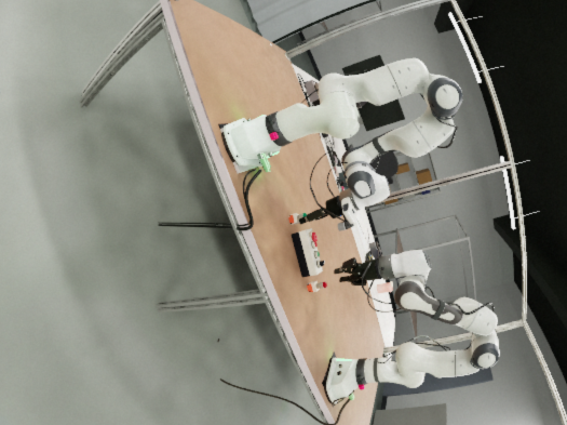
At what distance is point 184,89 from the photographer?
85.4 centimetres

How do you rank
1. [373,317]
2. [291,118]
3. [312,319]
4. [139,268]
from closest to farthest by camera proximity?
1. [291,118]
2. [312,319]
3. [139,268]
4. [373,317]

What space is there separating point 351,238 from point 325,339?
2.957ft

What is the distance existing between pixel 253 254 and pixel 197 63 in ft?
2.181

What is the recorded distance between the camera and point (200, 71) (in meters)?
0.843

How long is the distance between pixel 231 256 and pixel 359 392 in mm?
1178

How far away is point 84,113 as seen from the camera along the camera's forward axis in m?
1.121

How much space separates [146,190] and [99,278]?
538 millimetres

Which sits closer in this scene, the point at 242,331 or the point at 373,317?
the point at 242,331

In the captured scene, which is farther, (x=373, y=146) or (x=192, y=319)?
(x=192, y=319)

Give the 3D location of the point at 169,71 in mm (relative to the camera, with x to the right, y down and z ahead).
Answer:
(-809, -996, 1746)

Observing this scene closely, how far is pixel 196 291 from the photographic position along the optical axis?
4.978 feet

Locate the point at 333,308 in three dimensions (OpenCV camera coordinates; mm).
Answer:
(238, 460, 1303)

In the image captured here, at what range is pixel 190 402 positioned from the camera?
3.947 ft

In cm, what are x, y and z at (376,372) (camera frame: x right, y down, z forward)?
(38.1, 65.6, 100.4)

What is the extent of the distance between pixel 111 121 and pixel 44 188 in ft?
1.762

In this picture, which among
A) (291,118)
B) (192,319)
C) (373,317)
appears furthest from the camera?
(373,317)

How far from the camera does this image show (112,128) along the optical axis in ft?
4.162

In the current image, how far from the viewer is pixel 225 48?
1.032 metres

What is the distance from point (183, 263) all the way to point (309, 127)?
105.1 centimetres

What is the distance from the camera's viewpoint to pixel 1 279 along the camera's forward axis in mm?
645

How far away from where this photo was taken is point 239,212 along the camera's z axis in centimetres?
88.1

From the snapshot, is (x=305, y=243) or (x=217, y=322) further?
(x=217, y=322)
